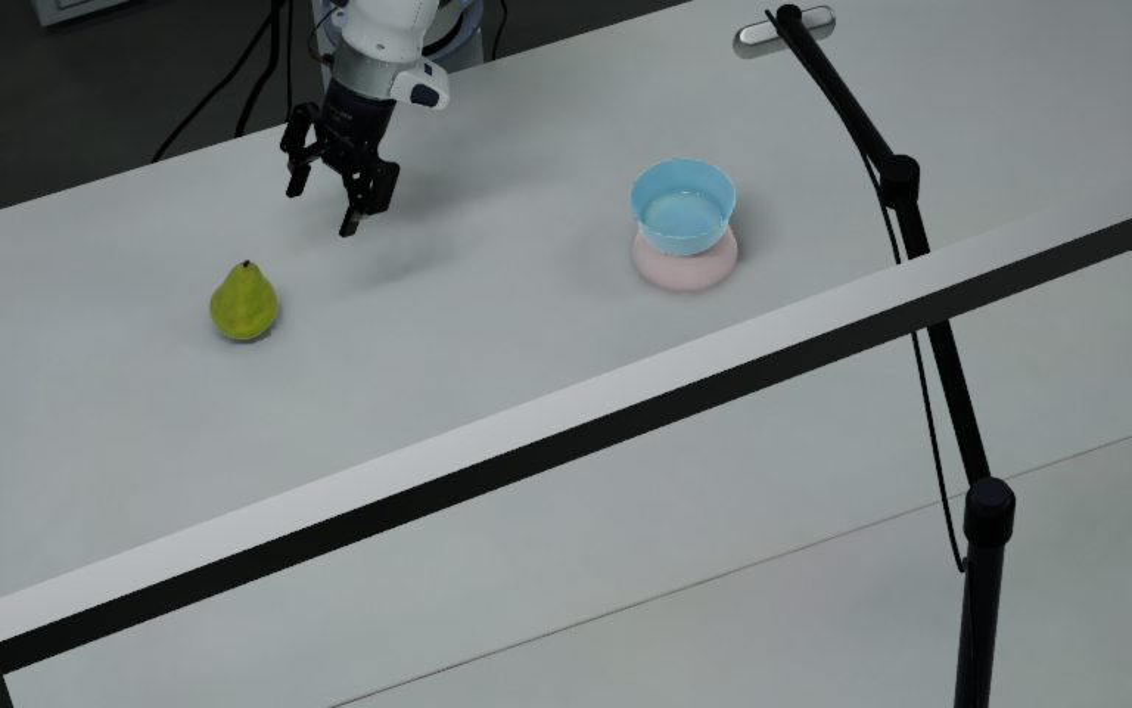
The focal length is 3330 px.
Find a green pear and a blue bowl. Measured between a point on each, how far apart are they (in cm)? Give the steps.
Green pear: at (248, 300), depth ~ 369.8 cm
Blue bowl: at (699, 208), depth ~ 376.7 cm
Offset across the image ~ 51.5 cm
Depth offset = 376.7 - 369.8 = 6.9 cm
Distance = sqrt(offset across the image**2 + depth offset**2) = sqrt(51.5**2 + 6.9**2) = 52.0 cm
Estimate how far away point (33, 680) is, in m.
3.471
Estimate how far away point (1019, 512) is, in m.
3.551
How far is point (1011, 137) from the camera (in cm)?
388.6
